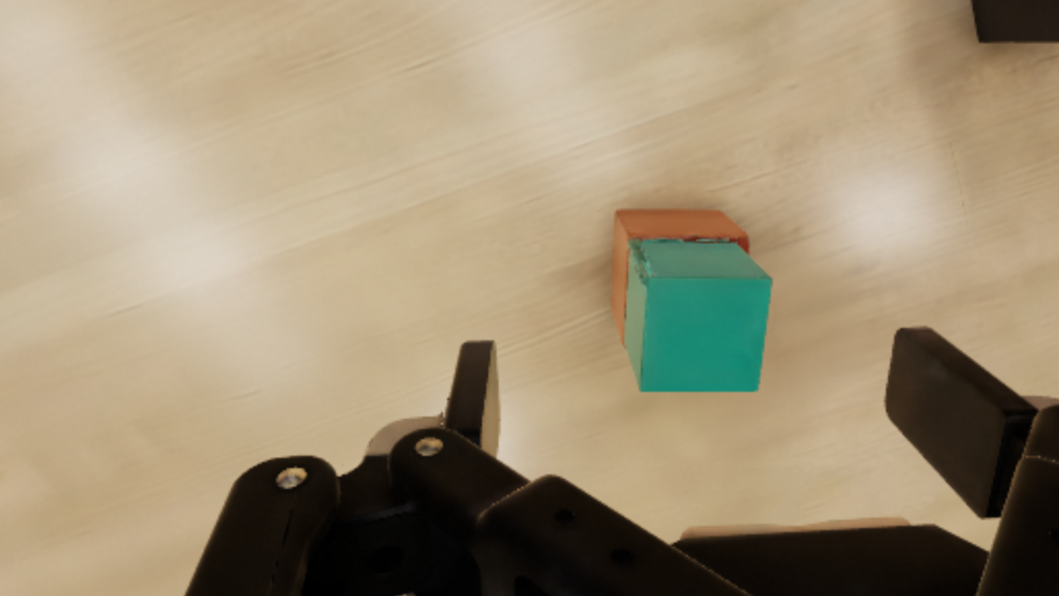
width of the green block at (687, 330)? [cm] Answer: approx. 5.5 centimeters
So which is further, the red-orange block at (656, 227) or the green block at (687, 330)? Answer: the red-orange block
